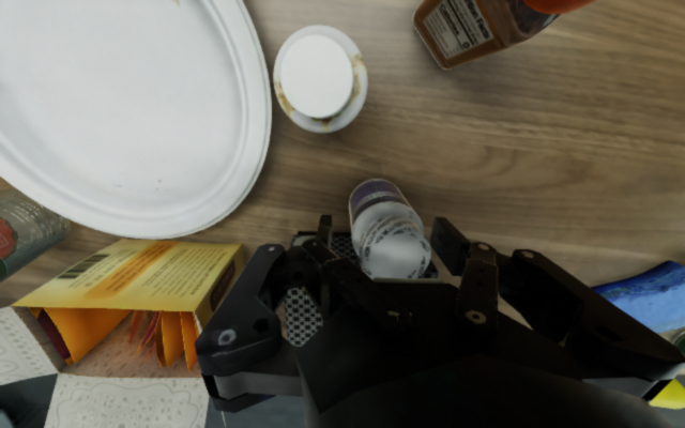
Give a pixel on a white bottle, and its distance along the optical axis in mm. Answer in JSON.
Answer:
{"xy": [370, 199], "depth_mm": 157}

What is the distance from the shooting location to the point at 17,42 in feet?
0.513

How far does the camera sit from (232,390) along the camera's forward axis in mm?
69

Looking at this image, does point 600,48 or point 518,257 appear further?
point 600,48

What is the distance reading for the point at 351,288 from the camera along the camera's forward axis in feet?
0.271

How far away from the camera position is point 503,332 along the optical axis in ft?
0.250

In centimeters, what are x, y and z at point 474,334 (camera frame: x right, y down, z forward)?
(3.9, 3.5, 6.9)

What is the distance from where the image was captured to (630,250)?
23.1cm

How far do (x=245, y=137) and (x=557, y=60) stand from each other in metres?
0.226

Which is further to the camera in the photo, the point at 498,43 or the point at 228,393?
the point at 498,43

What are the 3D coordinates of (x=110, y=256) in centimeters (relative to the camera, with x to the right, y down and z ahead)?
(-18.7, 3.4, 19.1)

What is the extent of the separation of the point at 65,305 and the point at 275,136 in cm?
17.0

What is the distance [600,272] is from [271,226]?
0.333 metres

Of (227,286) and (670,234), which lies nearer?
(227,286)

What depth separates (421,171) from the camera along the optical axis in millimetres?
197

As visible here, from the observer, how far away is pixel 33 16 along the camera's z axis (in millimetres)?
151

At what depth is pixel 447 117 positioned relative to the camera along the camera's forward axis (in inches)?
7.10
